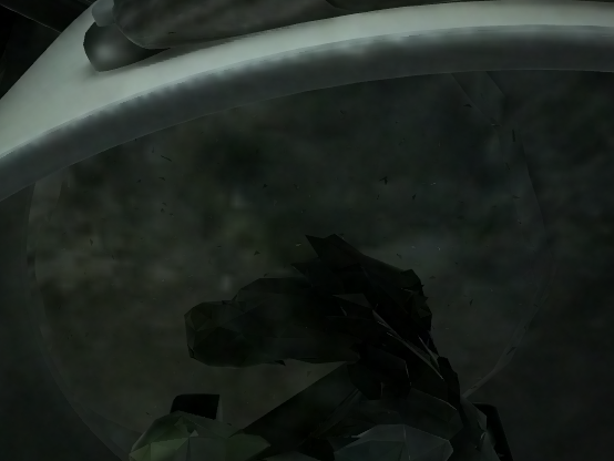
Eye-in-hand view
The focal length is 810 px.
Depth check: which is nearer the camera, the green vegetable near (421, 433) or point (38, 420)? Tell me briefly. The green vegetable near (421, 433), it seems.
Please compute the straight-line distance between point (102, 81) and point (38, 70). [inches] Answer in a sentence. It's about 1.4 inches.
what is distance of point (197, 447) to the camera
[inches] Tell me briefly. 3.7 inches.
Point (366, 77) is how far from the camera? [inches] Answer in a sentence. I'd say 2.7 inches.
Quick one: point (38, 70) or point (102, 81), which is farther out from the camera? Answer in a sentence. Point (38, 70) is further away.
